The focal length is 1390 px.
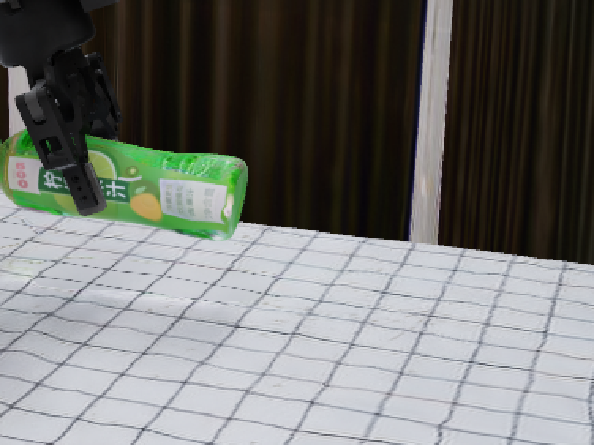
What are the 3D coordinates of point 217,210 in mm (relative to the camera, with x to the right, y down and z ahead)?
(-59, -9, 1041)

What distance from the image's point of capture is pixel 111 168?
1055 mm

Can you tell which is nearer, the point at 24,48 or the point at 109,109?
the point at 24,48

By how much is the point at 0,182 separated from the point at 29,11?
0.139 metres

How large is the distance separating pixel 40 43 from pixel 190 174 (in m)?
0.144

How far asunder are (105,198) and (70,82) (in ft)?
0.293

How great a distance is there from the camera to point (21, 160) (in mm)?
1059

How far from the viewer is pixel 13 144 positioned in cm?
106.7

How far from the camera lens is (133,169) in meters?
1.055

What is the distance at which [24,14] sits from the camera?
1015 millimetres

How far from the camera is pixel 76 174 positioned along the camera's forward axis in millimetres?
1038

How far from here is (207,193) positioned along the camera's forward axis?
3.419 feet

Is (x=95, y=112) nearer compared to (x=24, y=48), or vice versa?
(x=24, y=48)

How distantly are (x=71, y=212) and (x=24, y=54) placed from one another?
0.413ft

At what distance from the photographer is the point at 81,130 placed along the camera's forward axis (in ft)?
3.404

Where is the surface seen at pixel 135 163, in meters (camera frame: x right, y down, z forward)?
(-0.122, -0.045, 1.058)
